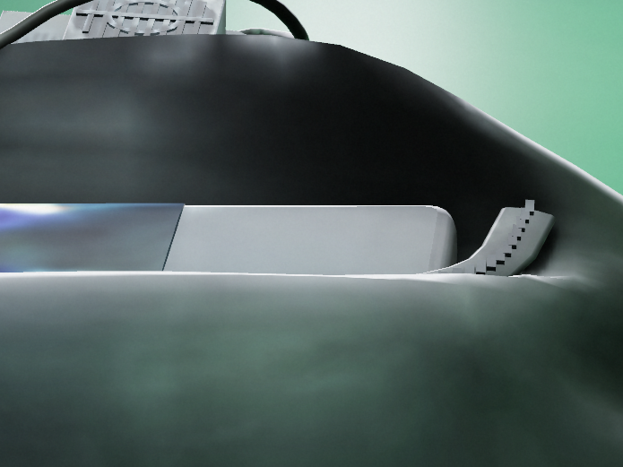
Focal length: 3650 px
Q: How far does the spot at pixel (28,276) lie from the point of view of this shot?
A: 850 mm
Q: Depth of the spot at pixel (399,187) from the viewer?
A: 925 mm
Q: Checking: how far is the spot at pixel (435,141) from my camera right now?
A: 915 mm
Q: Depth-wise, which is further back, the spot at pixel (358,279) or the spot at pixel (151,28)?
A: the spot at pixel (151,28)
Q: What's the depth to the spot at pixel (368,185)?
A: 930 mm
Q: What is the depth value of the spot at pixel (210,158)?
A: 945 mm
